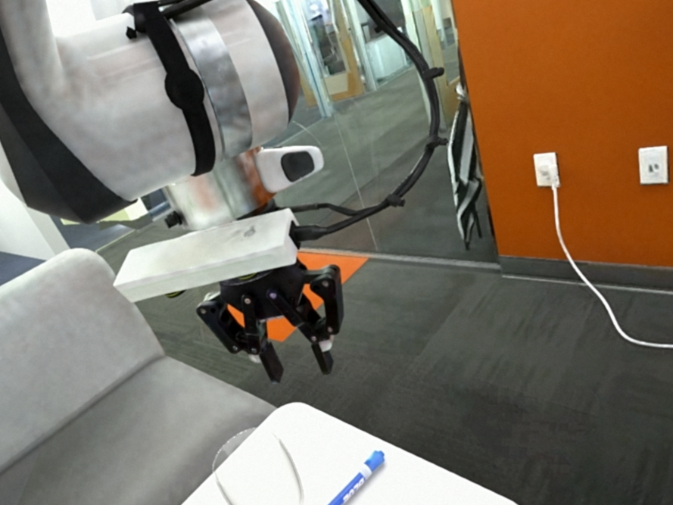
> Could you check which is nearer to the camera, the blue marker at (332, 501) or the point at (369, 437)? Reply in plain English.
The blue marker at (332, 501) is the nearer one.
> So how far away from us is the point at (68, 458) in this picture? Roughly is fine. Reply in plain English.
Roughly 1.2 meters from the viewpoint.
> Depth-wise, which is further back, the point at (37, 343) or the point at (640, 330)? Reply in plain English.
It's the point at (640, 330).
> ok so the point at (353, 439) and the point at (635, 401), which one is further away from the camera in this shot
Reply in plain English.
It's the point at (635, 401).
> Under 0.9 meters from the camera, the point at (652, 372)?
No.
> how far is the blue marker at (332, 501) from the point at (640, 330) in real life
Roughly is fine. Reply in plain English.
About 1.3 meters apart.
